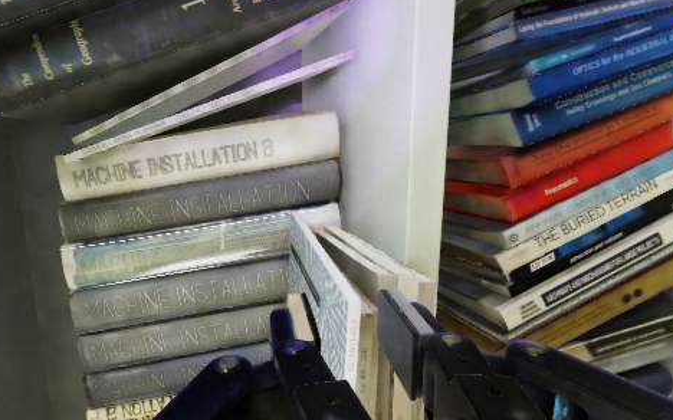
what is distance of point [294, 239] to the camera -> 35.5 cm
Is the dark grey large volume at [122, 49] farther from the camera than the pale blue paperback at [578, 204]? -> no
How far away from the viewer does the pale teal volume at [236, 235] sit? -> 38.5 cm
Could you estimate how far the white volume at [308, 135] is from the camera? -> 39.7 cm
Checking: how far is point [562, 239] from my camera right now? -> 49.0 cm
